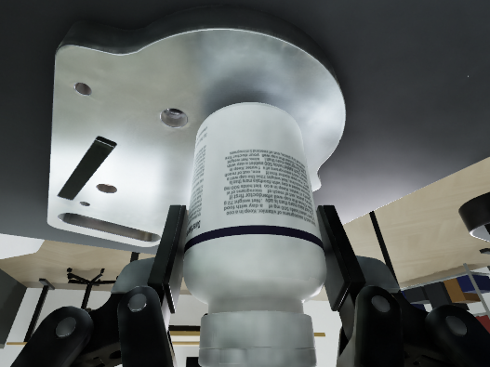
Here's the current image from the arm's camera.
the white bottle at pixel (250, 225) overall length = 8 centimeters
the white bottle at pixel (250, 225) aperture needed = 5 centimeters
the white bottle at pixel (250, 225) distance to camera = 9 centimeters
